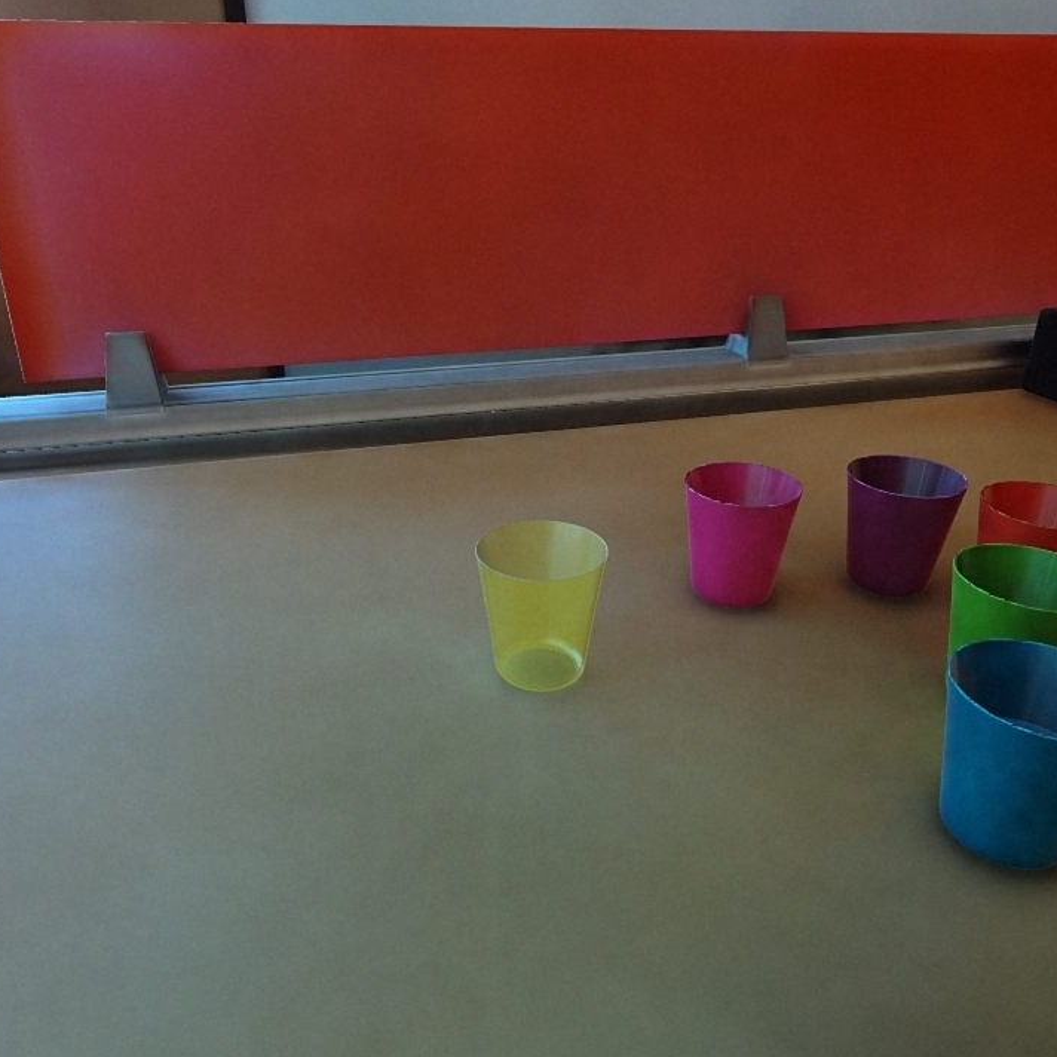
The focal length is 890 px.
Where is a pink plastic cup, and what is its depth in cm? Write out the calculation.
Location: (734, 496)
Edges: (743, 463), (743, 607)
Apparent span = 607 − 463 = 144 px
True span ≈ 10.5 cm
Distance = focal length × true span / apparent span = 890 × 10.5 / 144 = 64.9 cm
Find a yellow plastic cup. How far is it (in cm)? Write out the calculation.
Location: (555, 622)
Edges: (541, 519), (541, 691)
Apparent span = 691 − 519 = 172 px
True span ≈ 10.6 cm
Distance = focal length × true span / apparent span = 890 × 10.6 / 172 = 54.8 cm
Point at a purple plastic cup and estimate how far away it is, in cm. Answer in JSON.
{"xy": [901, 499], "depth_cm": 59.4}
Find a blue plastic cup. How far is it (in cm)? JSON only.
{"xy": [999, 762], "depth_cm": 38.8}
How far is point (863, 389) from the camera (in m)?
1.067
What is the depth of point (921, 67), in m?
0.957
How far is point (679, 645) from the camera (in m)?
0.585
